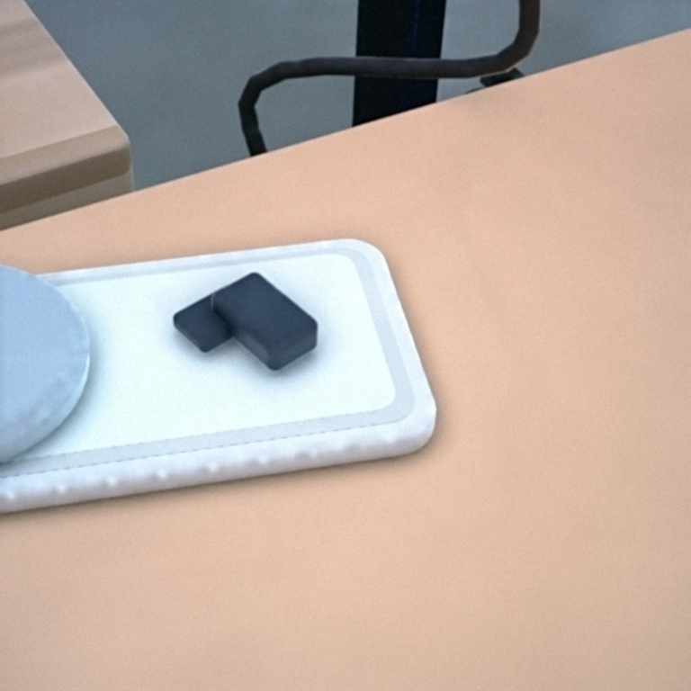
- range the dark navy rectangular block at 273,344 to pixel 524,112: 17 centimetres
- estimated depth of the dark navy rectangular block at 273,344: 37 centimetres
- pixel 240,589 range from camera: 34 centimetres
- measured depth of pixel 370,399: 37 centimetres
